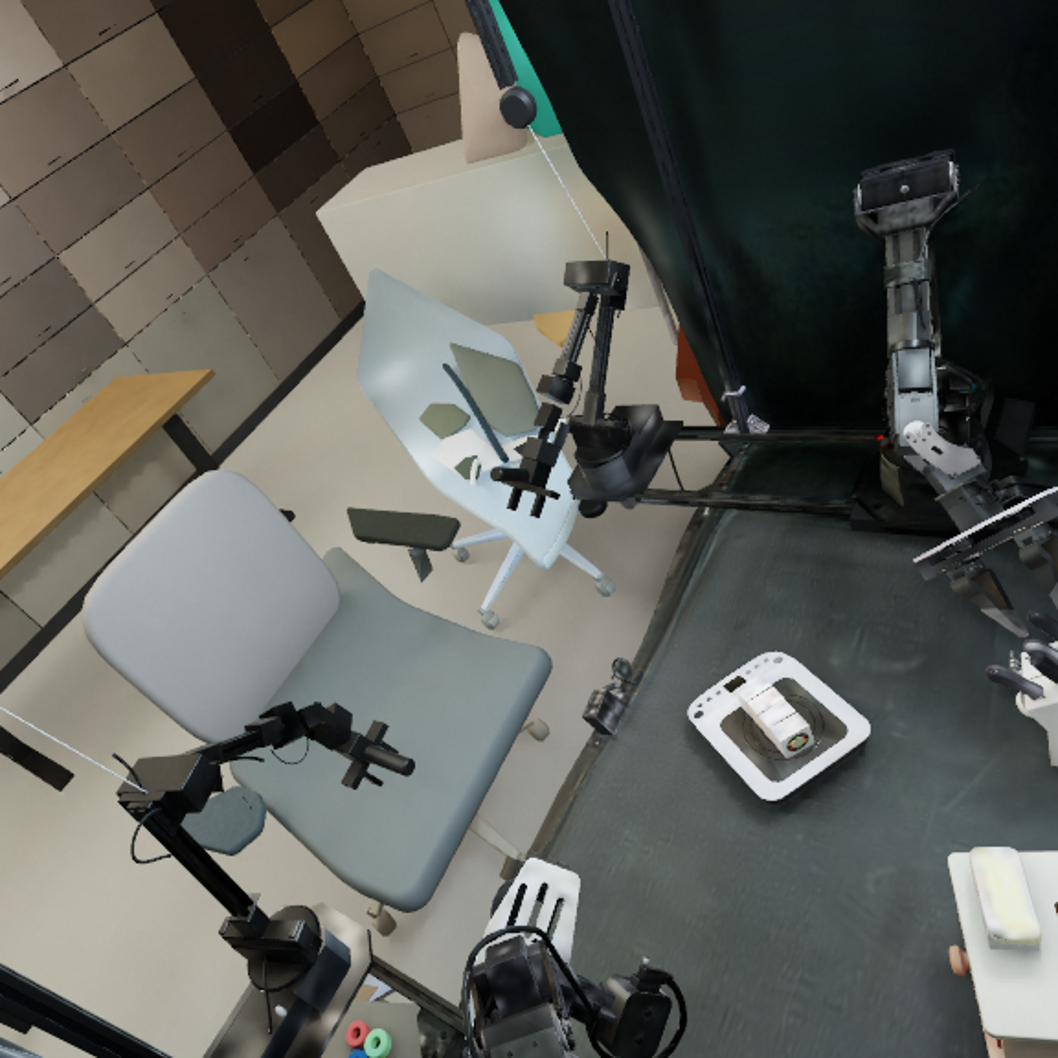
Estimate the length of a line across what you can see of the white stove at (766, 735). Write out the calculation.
Actual size ≈ 15.8 cm
Endpoints: (731, 767), (824, 683)
Size in the image = √((824 − 731)² + (767 − 683)²) = 125 px
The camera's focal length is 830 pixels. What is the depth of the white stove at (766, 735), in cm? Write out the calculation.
Distance = focal length × actual size ÷ size in the image = 830 × 15.8 ÷ 125 = 104.9 cm
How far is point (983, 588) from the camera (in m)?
0.859
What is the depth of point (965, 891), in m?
0.731
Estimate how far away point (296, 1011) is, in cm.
99.5
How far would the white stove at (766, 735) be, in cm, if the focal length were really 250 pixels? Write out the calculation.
Distance = focal length × actual size ÷ size in the image = 250 × 15.8 ÷ 125 = 31.6 cm
